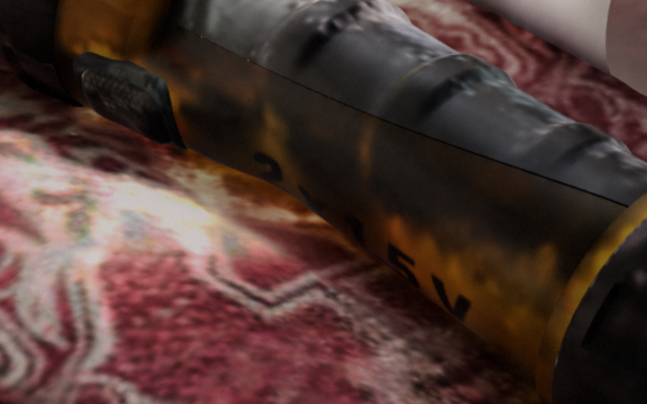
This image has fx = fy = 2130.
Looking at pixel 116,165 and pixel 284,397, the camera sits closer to pixel 284,397.
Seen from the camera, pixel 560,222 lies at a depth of 0.37 m.
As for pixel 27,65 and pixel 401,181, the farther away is pixel 27,65.
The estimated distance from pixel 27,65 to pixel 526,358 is 0.13 m.
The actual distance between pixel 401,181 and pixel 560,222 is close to 0.03 m.
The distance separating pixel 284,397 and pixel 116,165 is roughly 0.08 m.
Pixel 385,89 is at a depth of 0.40 m.
